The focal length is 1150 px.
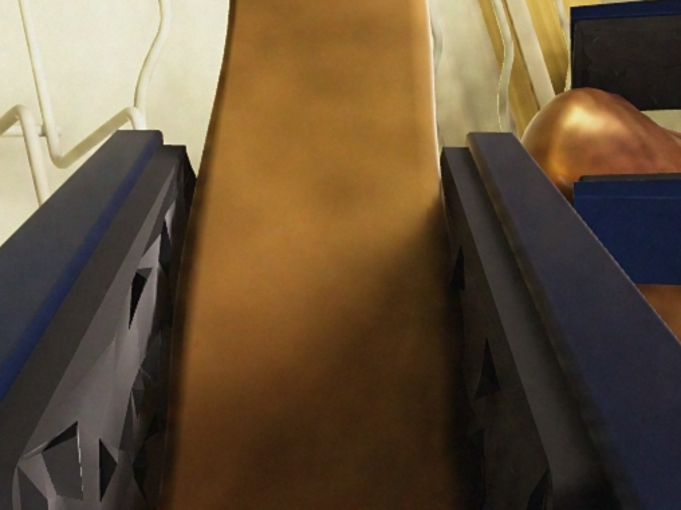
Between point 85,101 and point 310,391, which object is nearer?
point 310,391

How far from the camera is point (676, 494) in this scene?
0.129 feet

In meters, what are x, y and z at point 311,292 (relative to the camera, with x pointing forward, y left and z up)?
(0.070, 0.002, -0.002)

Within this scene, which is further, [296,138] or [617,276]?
[296,138]

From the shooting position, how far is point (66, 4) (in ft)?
1.112

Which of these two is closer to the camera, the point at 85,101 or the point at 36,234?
the point at 36,234

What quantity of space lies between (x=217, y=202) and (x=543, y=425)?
0.037 m

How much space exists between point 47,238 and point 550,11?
0.478 m

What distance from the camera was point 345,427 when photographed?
62mm

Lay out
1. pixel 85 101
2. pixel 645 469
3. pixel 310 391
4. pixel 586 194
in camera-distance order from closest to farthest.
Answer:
pixel 645 469 → pixel 310 391 → pixel 586 194 → pixel 85 101

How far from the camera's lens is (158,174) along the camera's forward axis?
0.080 meters

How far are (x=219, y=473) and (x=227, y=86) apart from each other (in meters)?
0.036

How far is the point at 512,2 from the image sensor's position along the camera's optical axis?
46.0cm

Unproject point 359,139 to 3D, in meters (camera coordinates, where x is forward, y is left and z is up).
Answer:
(0.082, -0.001, 0.008)

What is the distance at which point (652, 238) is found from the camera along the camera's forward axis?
214mm

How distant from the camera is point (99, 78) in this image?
338mm

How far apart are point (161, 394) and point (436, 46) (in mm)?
301

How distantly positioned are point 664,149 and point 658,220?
0.114 feet

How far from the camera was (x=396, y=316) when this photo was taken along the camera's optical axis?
6.8 cm

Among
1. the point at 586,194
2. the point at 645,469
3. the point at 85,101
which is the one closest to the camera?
the point at 645,469

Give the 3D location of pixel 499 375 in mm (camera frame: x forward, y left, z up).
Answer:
(55, -8, -6)

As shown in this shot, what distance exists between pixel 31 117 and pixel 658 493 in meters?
0.209

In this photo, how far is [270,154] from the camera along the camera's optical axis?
0.081 meters
